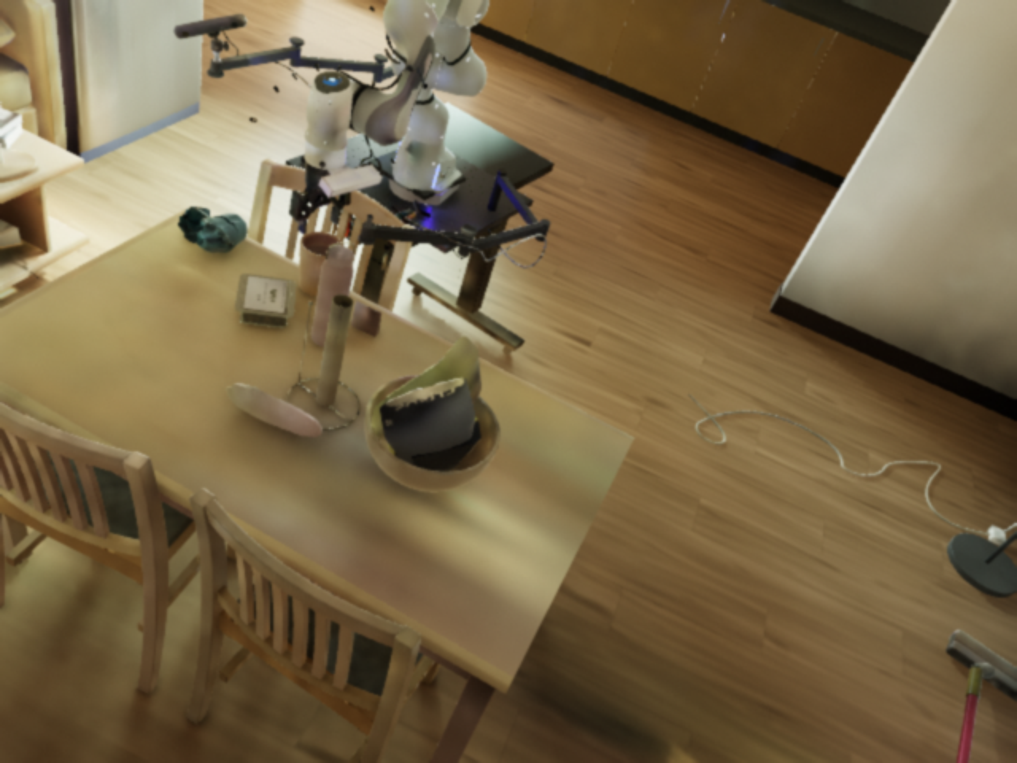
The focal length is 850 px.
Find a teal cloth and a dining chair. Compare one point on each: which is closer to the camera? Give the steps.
Teal cloth: pixel (215, 234), depth ≈ 205.8 cm
Dining chair: pixel (355, 654), depth ≈ 177.1 cm
Depths: 177.1 < 205.8
Closer to the camera: dining chair
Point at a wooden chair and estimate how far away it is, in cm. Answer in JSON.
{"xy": [37, 490], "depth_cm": 165.9}
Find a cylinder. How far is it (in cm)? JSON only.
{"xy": [337, 310], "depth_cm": 166.4}
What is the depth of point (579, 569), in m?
2.648
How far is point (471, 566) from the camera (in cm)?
163.8
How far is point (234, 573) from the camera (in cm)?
231.9
